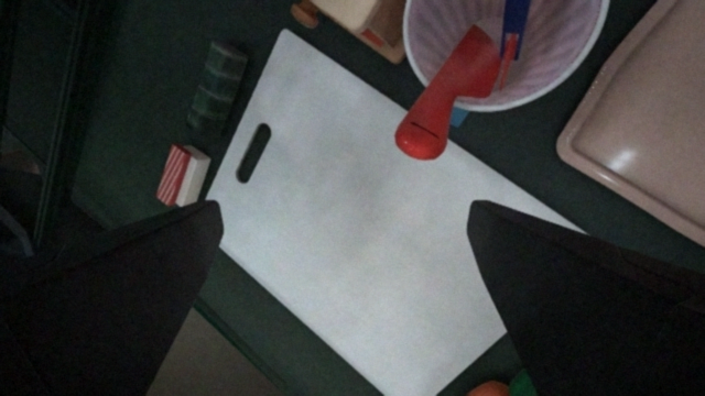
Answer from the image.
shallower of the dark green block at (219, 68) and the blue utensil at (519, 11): blue utensil
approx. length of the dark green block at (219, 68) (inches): 4
